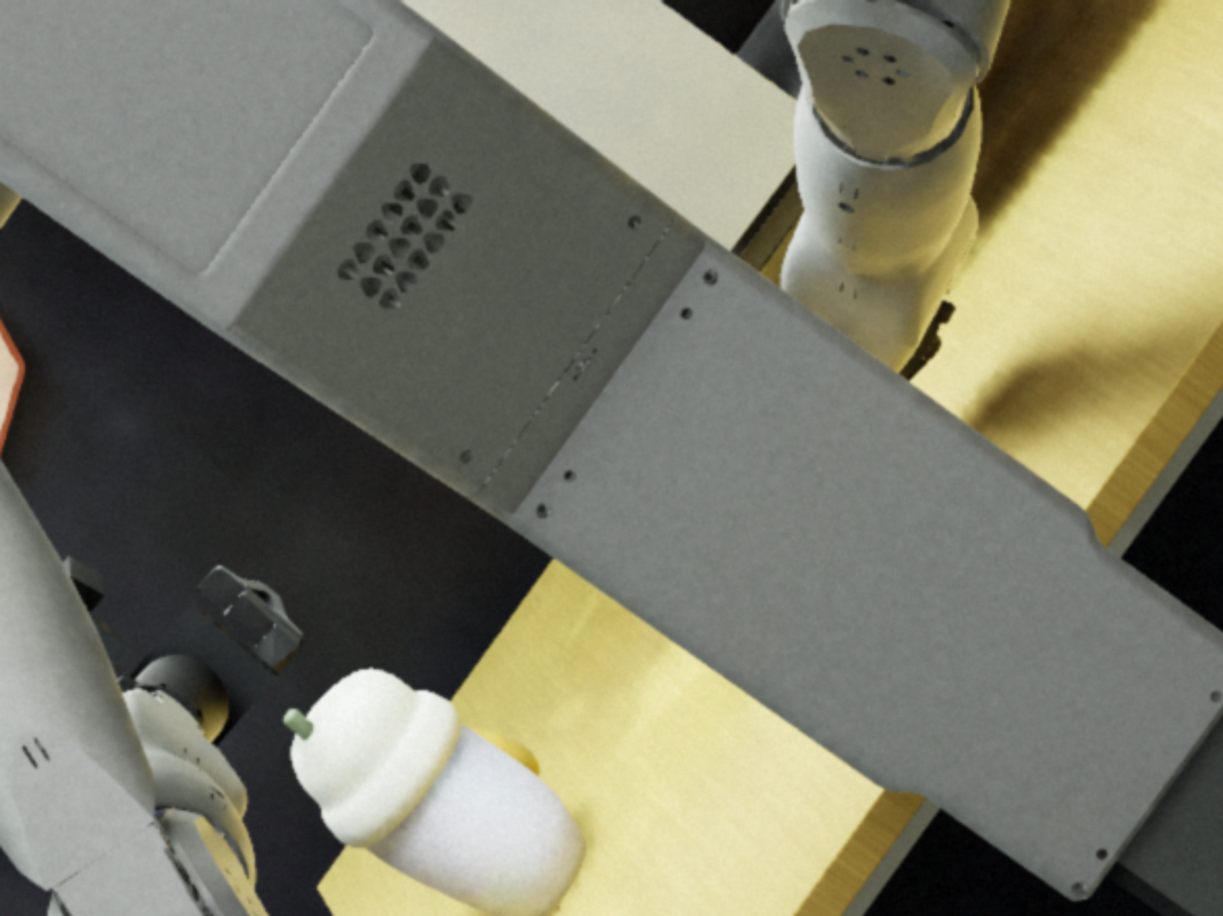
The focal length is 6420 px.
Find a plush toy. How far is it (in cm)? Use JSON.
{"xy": [502, 823], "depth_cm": 404.5}
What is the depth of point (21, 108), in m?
3.108
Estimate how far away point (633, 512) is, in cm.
337.9
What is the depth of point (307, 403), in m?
4.495
